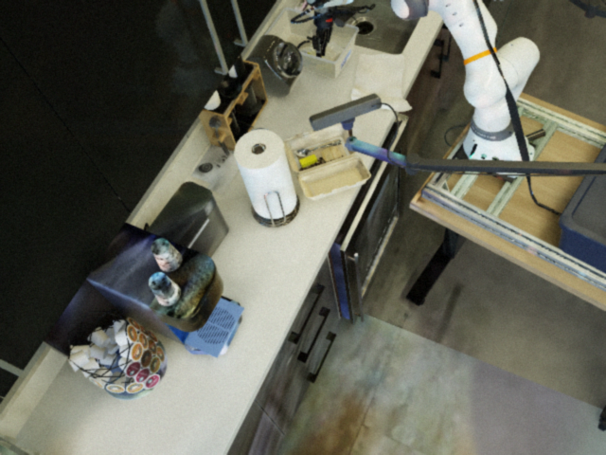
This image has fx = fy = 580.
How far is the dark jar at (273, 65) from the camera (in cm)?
206.7
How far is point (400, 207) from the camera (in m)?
2.64
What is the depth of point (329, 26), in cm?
209.3
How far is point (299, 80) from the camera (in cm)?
226.5
